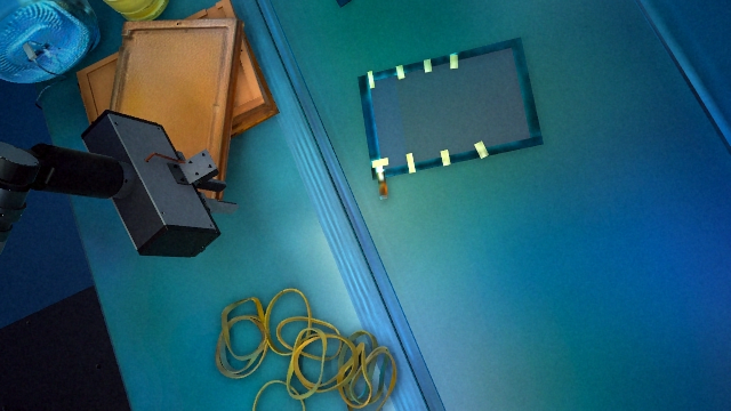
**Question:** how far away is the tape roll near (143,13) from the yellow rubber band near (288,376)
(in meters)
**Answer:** 0.560m

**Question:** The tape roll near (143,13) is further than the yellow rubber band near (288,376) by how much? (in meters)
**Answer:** 0.167m

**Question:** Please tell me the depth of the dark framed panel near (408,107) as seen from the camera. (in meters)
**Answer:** 0.946m

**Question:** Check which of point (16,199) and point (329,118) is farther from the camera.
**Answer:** Point (329,118)

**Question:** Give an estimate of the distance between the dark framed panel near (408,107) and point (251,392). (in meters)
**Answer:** 0.410m

